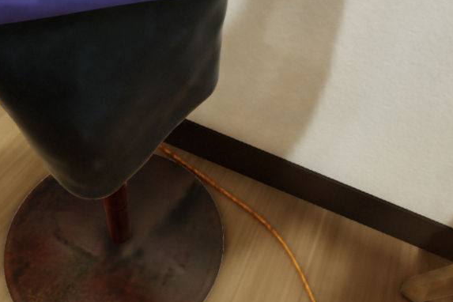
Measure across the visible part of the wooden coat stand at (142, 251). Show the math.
Real size ≈ 37.7 cm
Edge pixels: (4, 279), (223, 236)
Apparent size = √((223 − 4)² + (279 − 236)²) = 223 px
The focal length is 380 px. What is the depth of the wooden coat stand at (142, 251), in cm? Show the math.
Distance from the camera = focal length × real size / apparent size = 380 × 37.7 / 223 = 64.2 cm
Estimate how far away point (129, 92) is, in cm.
24.9
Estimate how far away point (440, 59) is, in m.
0.503
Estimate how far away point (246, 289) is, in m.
0.710
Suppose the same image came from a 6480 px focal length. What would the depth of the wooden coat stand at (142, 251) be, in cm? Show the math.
Distance from the camera = focal length × real size / apparent size = 6480 × 37.7 / 223 = 1095.5 cm
